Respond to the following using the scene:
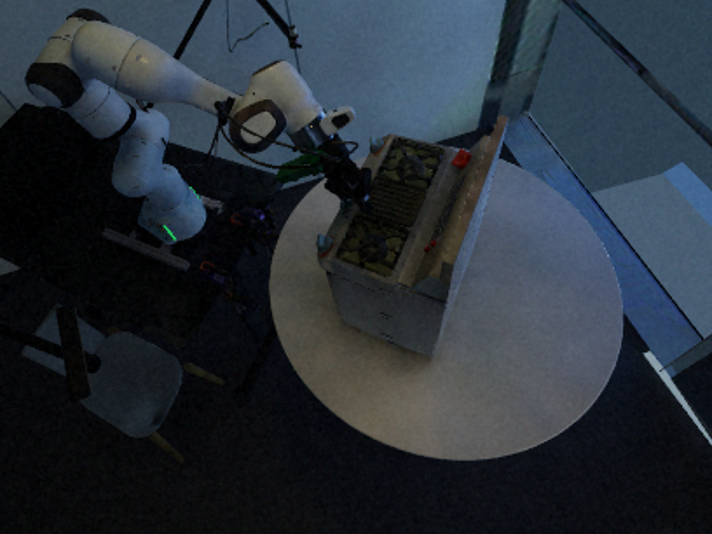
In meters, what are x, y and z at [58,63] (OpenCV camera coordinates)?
(-0.543, -0.368, 0.785)

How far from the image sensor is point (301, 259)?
1.47 m

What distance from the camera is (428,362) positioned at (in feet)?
4.37

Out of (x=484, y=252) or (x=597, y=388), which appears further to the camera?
(x=484, y=252)

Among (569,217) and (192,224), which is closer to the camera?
(192,224)

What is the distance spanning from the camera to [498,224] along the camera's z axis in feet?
4.91

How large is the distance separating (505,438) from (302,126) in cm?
85.2

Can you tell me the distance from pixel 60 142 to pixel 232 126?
3.730 ft

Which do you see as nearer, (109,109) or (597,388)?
(109,109)

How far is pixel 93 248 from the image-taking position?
1.49m

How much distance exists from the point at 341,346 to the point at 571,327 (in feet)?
1.88

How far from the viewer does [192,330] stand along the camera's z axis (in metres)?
1.35

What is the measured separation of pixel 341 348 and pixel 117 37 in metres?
0.93

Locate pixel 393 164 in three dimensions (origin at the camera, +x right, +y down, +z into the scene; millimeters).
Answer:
(92, -246, 1194)

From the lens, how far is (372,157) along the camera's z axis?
1191mm

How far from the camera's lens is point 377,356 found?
4.400 feet

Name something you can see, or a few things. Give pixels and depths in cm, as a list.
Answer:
- toy stove (409,248): 105.6 cm
- white chair (145,370): 197.0 cm

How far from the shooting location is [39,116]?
5.474 feet
